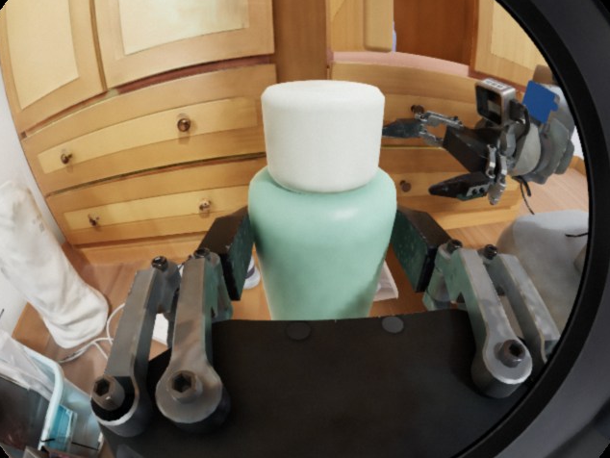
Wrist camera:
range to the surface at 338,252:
8.6 cm
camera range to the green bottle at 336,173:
7.9 cm
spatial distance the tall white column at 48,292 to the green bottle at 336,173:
66.2 cm
